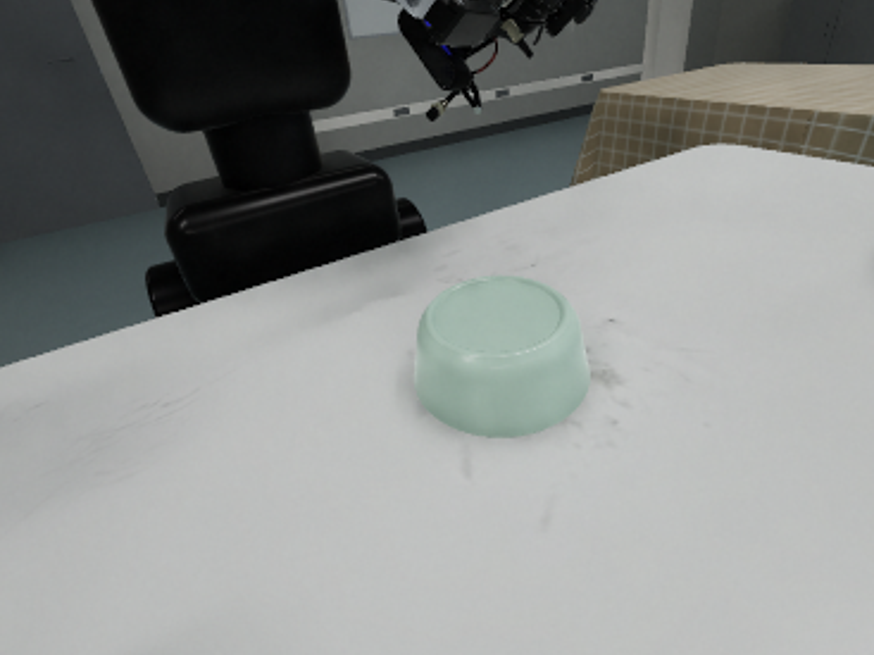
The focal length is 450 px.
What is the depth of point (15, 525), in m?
0.234
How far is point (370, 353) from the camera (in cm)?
33.1
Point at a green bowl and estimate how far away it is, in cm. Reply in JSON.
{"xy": [517, 363], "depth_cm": 24.0}
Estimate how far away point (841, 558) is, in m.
0.183
